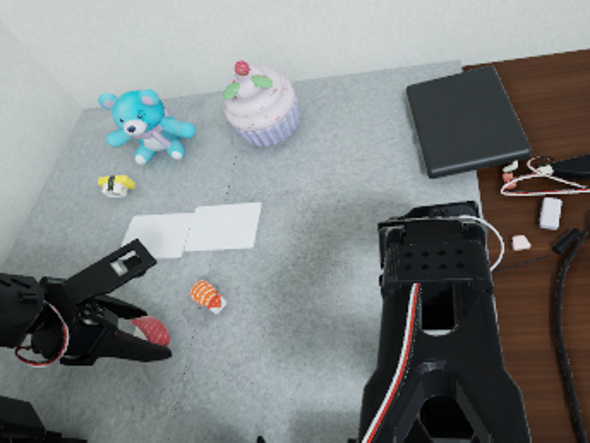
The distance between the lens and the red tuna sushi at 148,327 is 0.407 m.
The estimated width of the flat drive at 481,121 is 0.112 m.
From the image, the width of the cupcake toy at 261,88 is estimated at 0.101 m.
